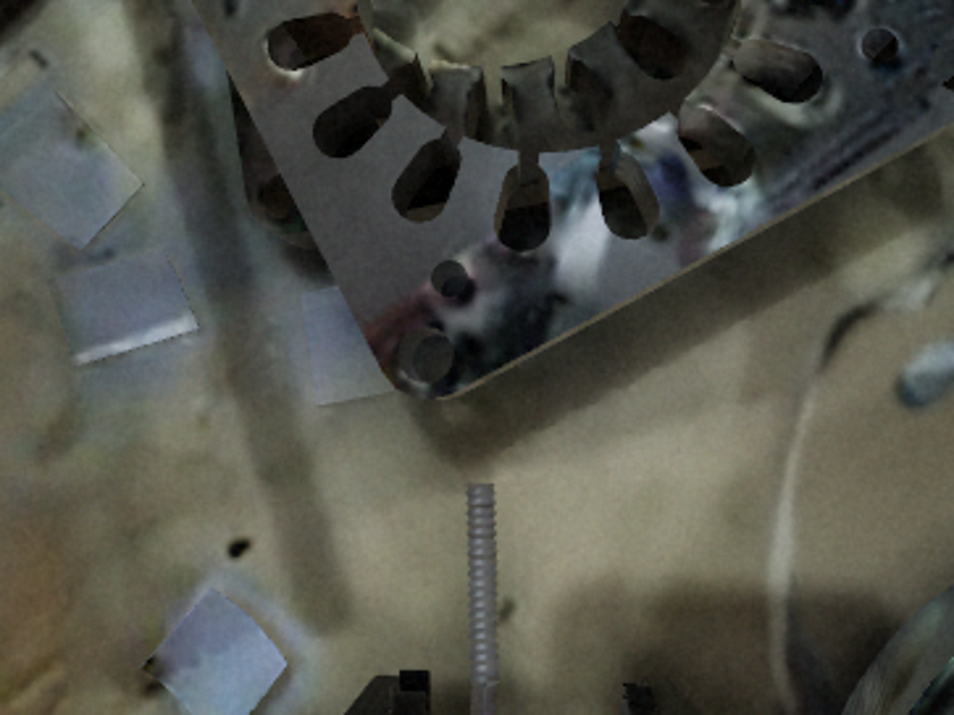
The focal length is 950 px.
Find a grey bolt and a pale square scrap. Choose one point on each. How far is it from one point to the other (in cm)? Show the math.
Grey bolt: at (484, 542), depth ≈ 11.6 cm
Pale square scrap: at (193, 663), depth ≈ 11.9 cm
Gap across the image ≈ 4.0 cm
Depth gap = 11.9 − 11.6 = 0.3 cm
Straight-line distance = √(gap across the image² + depth gap²) = √(4.0² + 0.3²) = 4.0 cm
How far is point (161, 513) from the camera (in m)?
0.124
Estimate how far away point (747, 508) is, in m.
0.118
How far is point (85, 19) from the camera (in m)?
0.136
